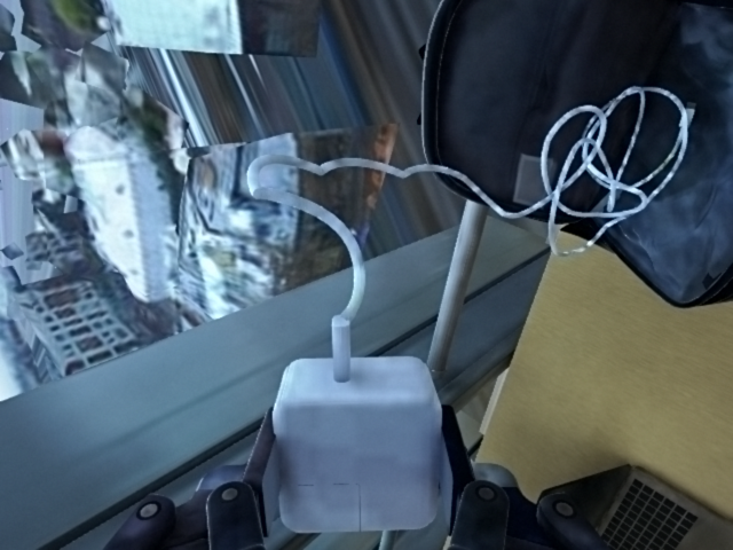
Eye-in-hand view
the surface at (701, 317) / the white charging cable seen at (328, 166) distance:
29.2 inches
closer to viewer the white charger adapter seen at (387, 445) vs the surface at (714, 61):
the white charger adapter seen at (387, 445)
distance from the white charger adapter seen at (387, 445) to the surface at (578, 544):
2.4 inches
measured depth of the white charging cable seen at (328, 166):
7.7 inches
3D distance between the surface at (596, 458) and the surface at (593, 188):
23.5 inches
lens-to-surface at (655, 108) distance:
20.6 inches
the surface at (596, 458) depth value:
34.9 inches
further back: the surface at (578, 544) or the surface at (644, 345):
the surface at (644, 345)
